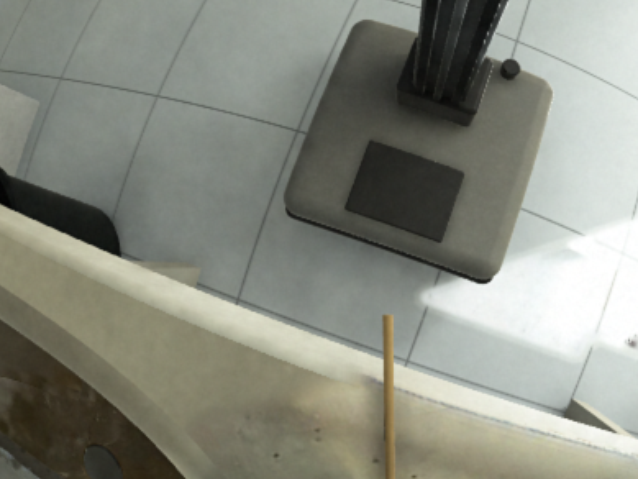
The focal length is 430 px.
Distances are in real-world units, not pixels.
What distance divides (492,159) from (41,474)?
0.847 meters

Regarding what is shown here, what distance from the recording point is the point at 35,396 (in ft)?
1.349

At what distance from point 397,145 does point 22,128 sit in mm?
1216

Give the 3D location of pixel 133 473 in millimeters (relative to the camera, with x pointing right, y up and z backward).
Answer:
(-211, -241, -389)

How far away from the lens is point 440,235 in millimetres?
799

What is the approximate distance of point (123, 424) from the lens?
15.43 inches

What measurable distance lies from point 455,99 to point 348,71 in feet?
0.852

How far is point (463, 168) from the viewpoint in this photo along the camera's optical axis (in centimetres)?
80.7

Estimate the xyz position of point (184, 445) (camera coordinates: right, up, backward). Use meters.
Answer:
(-0.055, -0.077, -0.149)

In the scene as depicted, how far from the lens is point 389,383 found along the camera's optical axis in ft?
0.440

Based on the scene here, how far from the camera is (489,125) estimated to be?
0.804 m

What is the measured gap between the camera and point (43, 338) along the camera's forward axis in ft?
0.548

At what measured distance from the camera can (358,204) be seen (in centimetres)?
83.0

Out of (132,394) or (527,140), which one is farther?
(527,140)

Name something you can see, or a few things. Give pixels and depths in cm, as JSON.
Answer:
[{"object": "tan wooden skewer", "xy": [387, 404], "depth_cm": 13.4}]

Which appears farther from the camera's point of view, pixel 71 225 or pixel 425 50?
pixel 71 225

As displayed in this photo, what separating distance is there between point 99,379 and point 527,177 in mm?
837

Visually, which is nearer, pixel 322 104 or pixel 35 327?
pixel 35 327
